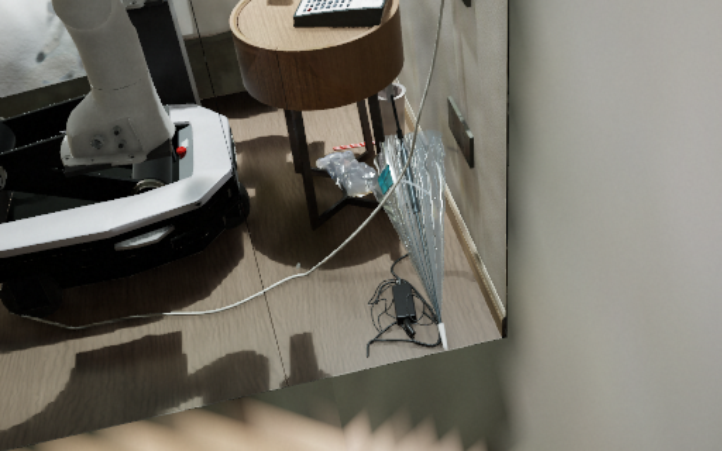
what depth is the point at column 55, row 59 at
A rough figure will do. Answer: 2.4 m
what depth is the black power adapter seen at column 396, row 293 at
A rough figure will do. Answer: 2.0 m
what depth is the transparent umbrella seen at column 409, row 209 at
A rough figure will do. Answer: 2.0 m
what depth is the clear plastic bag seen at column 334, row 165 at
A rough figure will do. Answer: 2.4 m
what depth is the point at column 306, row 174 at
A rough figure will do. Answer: 2.1 m
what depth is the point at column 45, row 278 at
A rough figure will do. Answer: 2.0 m
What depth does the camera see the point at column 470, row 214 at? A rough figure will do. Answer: 2.0 m
